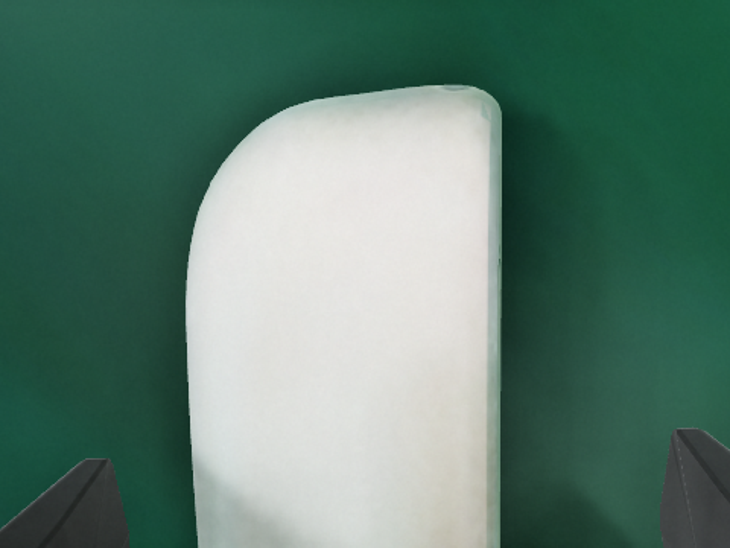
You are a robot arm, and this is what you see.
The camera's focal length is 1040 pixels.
closer one? point <470, 162> / point <665, 168> Point <470, 162>
Which object has the greater depth, point <470, 32> or point <344, 276>? Point <470, 32>
Is it the case that point <526, 277> is closer to the camera than point <485, 378>? No
What's the camera's distance to point <641, 224>? 0.141 meters
